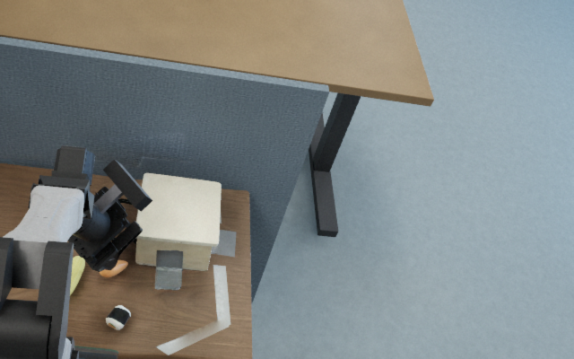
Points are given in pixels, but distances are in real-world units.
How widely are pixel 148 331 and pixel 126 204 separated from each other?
288 mm

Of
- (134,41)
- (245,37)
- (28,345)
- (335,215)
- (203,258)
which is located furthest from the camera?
(335,215)

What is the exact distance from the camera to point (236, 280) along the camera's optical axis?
120.0cm

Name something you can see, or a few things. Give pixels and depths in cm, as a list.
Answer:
- cream drawer cabinet [183, 214]: 114.8 cm

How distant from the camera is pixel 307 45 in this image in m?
1.757

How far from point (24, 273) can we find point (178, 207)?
495 mm

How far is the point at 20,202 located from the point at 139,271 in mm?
276

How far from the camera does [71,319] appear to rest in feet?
3.519

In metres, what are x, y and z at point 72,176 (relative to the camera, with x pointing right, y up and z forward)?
(-0.314, 0.005, 0.909)

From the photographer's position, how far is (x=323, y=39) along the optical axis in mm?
1794

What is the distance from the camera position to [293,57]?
1.703 m

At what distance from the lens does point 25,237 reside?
66.6cm

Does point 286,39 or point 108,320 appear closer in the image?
point 108,320

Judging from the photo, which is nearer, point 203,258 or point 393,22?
point 203,258

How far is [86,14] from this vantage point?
1.620m

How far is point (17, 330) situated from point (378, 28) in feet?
4.996

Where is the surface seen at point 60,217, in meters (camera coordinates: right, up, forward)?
(-0.268, -0.045, 0.737)

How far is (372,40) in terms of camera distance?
185.0cm
